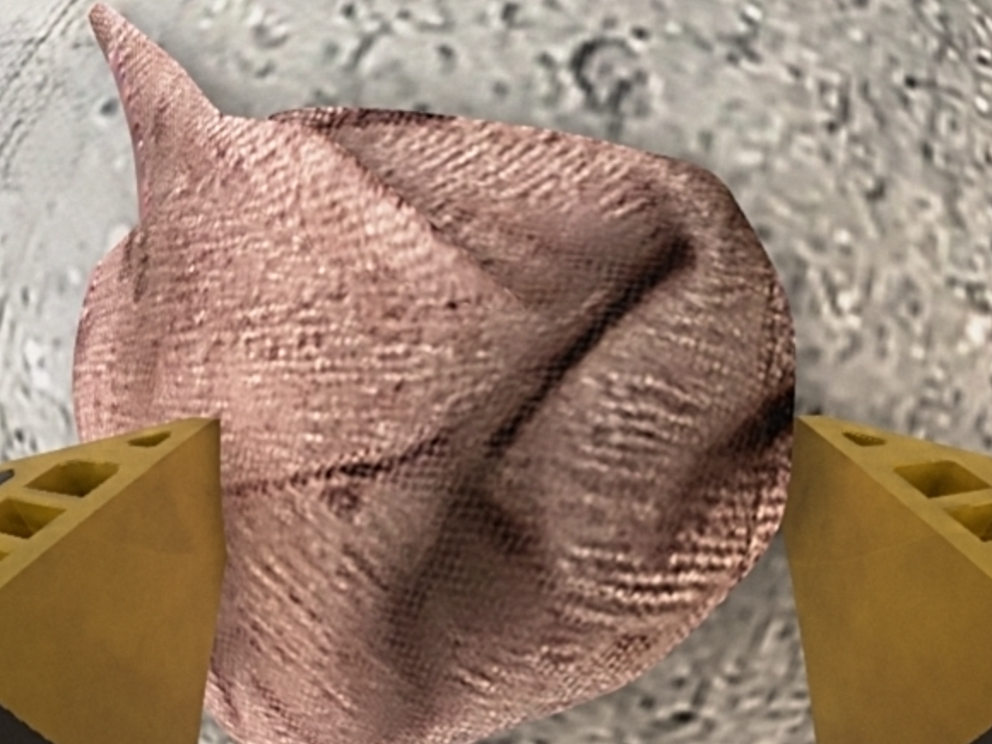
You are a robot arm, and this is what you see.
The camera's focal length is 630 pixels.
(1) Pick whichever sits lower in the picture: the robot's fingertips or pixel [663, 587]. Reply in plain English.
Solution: In the picture, pixel [663, 587] appears lower than the robot's fingertips.
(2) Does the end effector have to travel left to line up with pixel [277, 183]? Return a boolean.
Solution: true
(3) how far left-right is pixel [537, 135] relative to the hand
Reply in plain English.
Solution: Should be 0.5 centimetres right.
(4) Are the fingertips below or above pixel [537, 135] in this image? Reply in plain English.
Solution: The fingertips appear below pixel [537, 135] in the image.
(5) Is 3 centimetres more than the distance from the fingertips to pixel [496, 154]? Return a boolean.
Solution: false
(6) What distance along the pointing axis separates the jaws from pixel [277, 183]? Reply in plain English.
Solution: Close to 2.2 centimetres.
